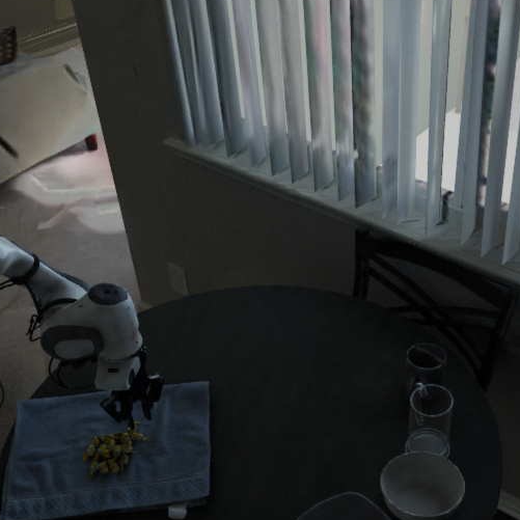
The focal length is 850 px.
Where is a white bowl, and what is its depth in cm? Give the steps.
Position in the image: (427, 493)
Edges: (381, 488), (464, 488)
Apparent span = 464 - 381 = 83 px
Real span ≈ 16.0 cm
Depth = focal length × real span / apparent span = 850 × 16.0 / 83 = 163.9 cm
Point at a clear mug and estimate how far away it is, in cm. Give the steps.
Position in the image: (433, 403)
Edges: (409, 417), (450, 422)
Apparent span = √((450 - 409)² + (422 - 417)²) = 41 px
Real span ≈ 8.2 cm
Depth = focal length × real span / apparent span = 850 × 8.2 / 41 = 170.0 cm
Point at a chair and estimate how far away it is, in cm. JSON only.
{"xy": [457, 273], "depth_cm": 209.1}
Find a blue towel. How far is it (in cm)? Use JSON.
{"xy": [182, 432], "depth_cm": 183.1}
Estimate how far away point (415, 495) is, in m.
1.69
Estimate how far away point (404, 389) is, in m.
1.93
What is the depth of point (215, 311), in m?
2.14
